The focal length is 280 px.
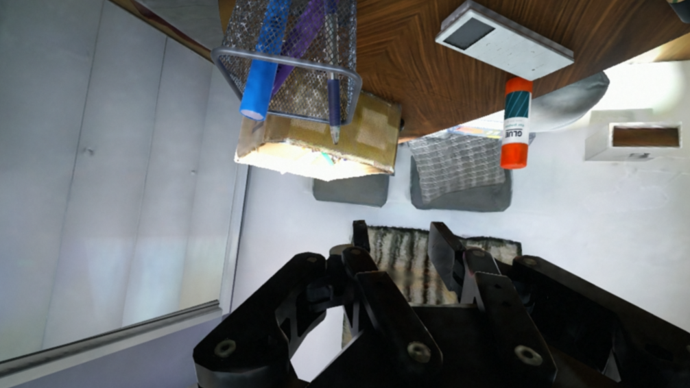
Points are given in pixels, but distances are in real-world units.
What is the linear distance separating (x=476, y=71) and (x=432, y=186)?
152.1 cm

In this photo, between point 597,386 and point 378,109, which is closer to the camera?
point 597,386

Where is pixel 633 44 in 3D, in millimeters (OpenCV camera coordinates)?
(262, -136, 257)

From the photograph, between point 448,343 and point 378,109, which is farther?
point 378,109

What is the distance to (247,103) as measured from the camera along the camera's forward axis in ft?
0.658

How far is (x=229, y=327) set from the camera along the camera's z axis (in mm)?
79

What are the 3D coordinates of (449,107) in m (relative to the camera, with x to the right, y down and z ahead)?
(0.160, -0.133, 0.435)

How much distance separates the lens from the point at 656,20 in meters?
0.228

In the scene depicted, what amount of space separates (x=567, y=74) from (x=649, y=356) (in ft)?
1.128

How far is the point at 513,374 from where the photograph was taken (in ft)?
0.210

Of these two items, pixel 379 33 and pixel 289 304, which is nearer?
pixel 289 304

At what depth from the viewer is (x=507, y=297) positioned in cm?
8.7

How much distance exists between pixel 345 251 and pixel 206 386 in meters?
0.065

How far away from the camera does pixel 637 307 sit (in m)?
0.089

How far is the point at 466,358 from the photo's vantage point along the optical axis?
0.072 m

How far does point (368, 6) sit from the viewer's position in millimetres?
255

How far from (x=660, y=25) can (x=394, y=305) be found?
335mm

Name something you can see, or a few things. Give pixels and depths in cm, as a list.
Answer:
- blue marker (258, 93): 20.3 cm
- glue stick (517, 104): 32.6 cm
- white remote (514, 44): 25.4 cm
- mesh pen holder (344, 5): 25.0 cm
